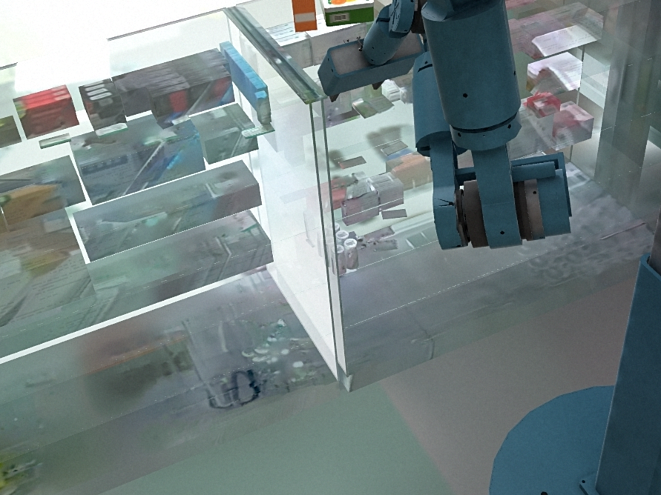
Does the surface at 360,51 fall at a range of less than 3 feet from the camera? Answer: no
Report the depth value at the surface at 508,455. In feet, please. Answer: roughly 5.5 feet
Which is closer to the camera if you compare the surface at 524,451 and the surface at 490,24? Answer: the surface at 490,24
Guess how far the surface at 521,227 is from the lens. In feet, please. Answer: roughly 3.2 feet
Could you check which is nearer to the camera, the surface at 452,110 or the surface at 576,466? Answer: the surface at 452,110
